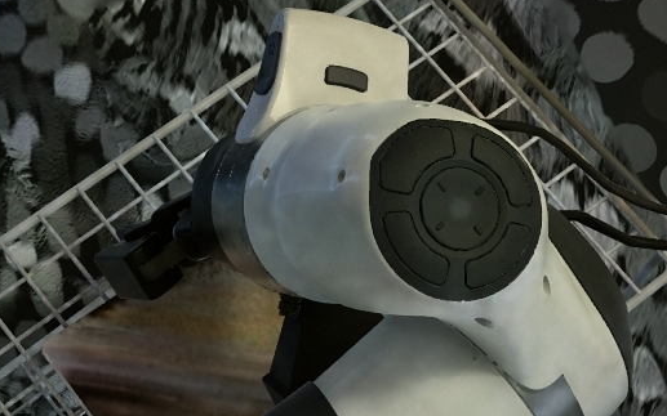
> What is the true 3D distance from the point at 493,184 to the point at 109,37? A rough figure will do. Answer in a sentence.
The direct distance between the point at 493,184 and the point at 109,37 works out to 31 inches.
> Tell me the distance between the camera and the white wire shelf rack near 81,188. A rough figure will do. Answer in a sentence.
As far as I can tell, the white wire shelf rack near 81,188 is 42 inches from the camera.
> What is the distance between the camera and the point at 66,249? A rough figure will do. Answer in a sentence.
The camera is separated from the point at 66,249 by 41 inches.
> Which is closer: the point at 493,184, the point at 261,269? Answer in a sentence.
The nearer to the camera, of the point at 493,184 and the point at 261,269, is the point at 493,184.
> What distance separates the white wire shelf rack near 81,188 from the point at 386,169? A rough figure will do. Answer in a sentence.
The direct distance between the white wire shelf rack near 81,188 and the point at 386,169 works out to 15 inches.
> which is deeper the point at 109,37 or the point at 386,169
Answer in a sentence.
Out of the point at 109,37 and the point at 386,169, the one further from the camera is the point at 109,37.
